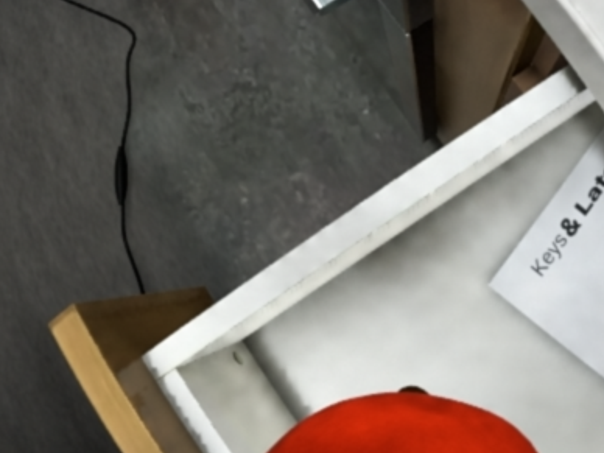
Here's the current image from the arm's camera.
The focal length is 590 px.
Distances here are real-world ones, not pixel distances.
Q1. How far is it from the spot at pixel column 147, row 333 over to the spot at pixel column 231, row 182?
A1. 85.5 cm.

Q2. Out of the spot at pixel column 242, row 393 and the spot at pixel column 148, row 251, which is closer in?
A2. The spot at pixel column 242, row 393.

Q3. What's the camera-distance offset of the spot at pixel column 231, row 182 beyond the spot at pixel column 147, row 333?
A3. 84.2 cm.

Q4. So how far away from us is the spot at pixel column 94, row 294 in this picture?
A4. 119.1 cm.

Q5. Checking: how far is the spot at pixel column 559, row 333 from my camera right now?
A5. 30.1 cm.

Q6. What is the distance between the camera and the spot at pixel column 55, row 167?
A6. 122.9 cm.

